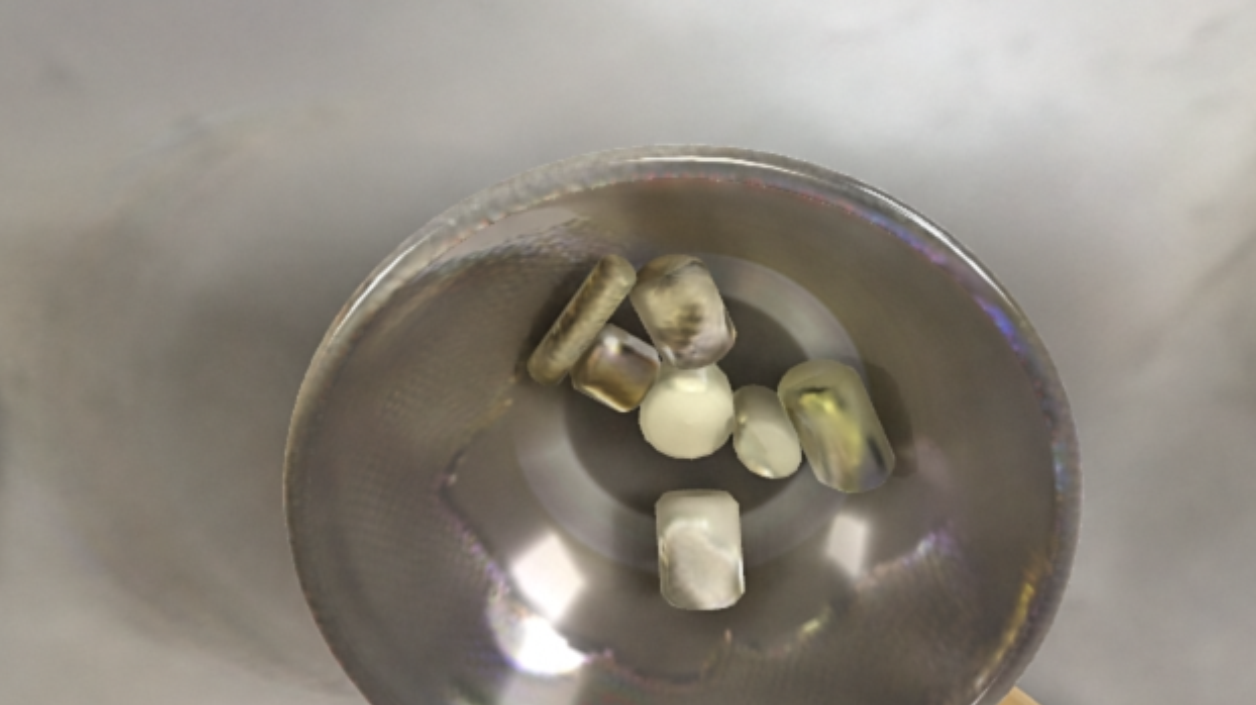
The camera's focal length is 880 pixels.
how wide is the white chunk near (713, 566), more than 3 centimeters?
No
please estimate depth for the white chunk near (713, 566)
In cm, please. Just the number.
20.0
